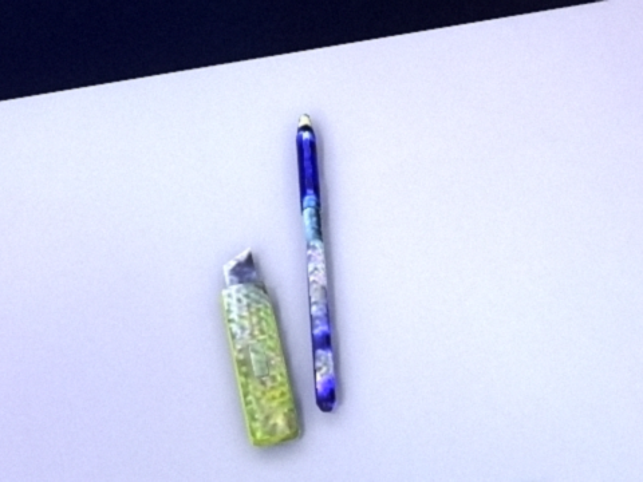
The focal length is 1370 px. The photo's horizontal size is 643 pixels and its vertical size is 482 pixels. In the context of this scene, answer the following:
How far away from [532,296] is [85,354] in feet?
0.631

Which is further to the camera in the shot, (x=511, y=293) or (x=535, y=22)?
(x=535, y=22)

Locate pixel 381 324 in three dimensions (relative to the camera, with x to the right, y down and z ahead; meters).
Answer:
(0.025, 0.036, 0.584)

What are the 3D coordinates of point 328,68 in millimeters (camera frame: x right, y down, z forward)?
(4, -84, 670)

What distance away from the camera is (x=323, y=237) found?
2.008 feet

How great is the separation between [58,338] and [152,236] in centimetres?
6.4

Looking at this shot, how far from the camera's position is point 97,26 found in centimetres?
69.3

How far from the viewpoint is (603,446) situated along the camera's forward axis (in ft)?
1.796

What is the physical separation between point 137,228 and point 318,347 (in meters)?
0.108

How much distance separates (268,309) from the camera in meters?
0.582

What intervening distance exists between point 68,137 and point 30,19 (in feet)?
0.273

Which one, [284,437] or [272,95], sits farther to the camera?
[272,95]

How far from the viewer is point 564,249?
60.3 centimetres

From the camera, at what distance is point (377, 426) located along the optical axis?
55.6 cm

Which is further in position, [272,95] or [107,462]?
[272,95]

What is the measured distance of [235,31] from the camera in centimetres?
68.7

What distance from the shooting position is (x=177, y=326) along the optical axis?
588 millimetres
